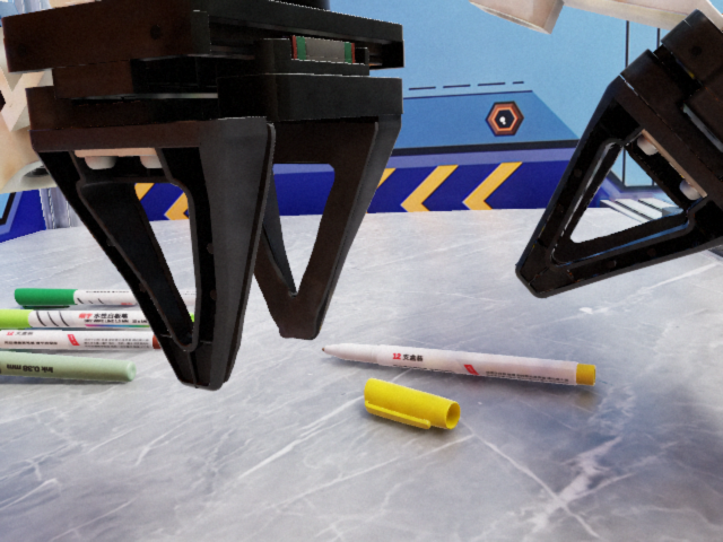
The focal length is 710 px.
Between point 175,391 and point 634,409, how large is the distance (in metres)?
0.198

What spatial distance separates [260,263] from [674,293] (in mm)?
313

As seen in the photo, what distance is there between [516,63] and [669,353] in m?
0.638

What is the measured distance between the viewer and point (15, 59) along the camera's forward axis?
6.79 inches

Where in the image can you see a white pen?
(467, 361)

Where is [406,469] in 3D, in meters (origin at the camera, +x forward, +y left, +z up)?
(0.244, -0.015, -0.068)

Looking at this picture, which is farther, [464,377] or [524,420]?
[464,377]

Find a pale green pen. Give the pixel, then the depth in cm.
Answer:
[104,373], 33.4 cm

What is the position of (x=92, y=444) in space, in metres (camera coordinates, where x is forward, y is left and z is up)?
(0.273, 0.104, -0.067)

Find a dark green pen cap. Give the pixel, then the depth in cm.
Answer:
[43,302], 47.6 cm

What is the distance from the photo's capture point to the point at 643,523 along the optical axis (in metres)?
0.206

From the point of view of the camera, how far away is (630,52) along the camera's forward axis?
88.3 cm

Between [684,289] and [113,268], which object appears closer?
[684,289]

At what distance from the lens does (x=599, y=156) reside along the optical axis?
9.37 inches

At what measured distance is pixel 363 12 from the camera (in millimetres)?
906

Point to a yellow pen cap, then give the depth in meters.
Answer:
(411,408), 0.273 meters

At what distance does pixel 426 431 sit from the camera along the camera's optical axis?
0.271 meters

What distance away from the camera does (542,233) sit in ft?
0.864

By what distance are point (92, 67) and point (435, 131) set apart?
0.797 meters

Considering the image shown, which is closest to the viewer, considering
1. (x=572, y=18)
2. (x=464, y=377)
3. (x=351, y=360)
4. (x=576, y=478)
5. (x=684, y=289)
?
(x=576, y=478)

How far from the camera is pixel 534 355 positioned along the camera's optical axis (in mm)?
348
